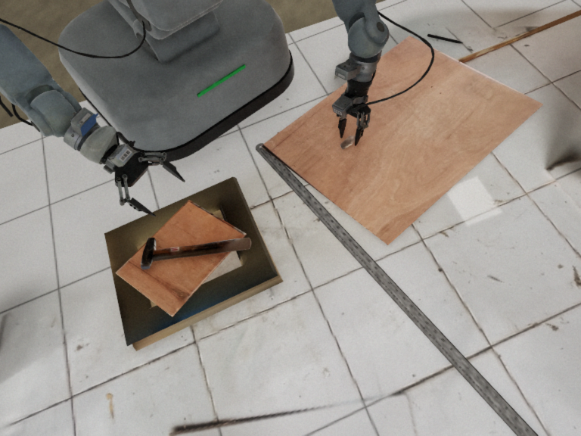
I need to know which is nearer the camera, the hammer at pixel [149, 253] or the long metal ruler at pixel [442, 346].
long metal ruler
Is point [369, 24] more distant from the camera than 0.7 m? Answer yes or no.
yes
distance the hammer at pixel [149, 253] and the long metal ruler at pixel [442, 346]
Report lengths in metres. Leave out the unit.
0.7
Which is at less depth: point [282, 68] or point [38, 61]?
point [38, 61]
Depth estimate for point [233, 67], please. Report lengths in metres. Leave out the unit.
1.4
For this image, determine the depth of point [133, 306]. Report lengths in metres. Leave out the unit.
1.2
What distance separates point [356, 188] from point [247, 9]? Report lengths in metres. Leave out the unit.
0.6
